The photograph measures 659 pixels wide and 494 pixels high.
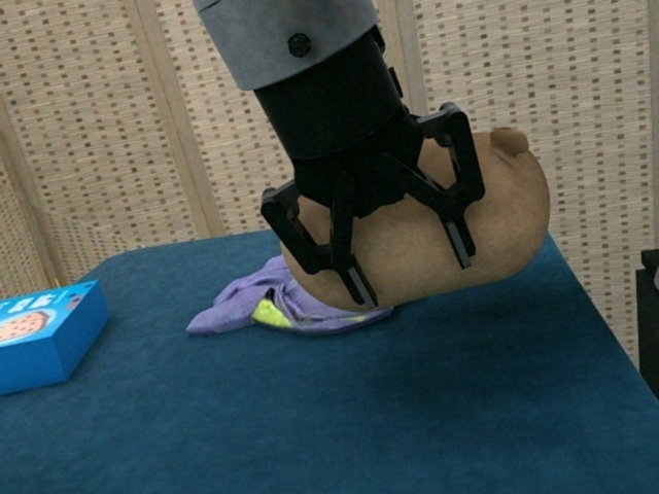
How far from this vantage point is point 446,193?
0.383 metres

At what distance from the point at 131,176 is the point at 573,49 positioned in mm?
988

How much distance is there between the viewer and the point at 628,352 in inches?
54.03

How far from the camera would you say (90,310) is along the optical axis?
703 mm

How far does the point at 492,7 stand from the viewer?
1193 mm

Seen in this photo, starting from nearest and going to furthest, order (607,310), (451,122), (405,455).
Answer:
1. (451,122)
2. (405,455)
3. (607,310)

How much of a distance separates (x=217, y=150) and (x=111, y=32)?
13.03 inches

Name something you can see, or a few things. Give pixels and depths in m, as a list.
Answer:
- blue box [53, 352]: 0.599 m

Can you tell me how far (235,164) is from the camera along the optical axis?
4.486 ft

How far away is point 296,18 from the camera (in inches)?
11.24

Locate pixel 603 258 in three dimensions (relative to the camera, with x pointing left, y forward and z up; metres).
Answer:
(-0.608, 1.312, -0.026)

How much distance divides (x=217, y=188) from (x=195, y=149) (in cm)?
10.3

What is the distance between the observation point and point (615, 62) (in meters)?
1.172

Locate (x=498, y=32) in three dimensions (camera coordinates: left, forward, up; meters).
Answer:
(-0.345, 1.206, 0.437)

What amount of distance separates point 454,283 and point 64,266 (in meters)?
1.211

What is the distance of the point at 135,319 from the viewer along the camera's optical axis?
73.6 centimetres

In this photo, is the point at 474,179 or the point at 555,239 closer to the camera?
the point at 474,179

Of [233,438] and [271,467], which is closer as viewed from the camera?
[271,467]
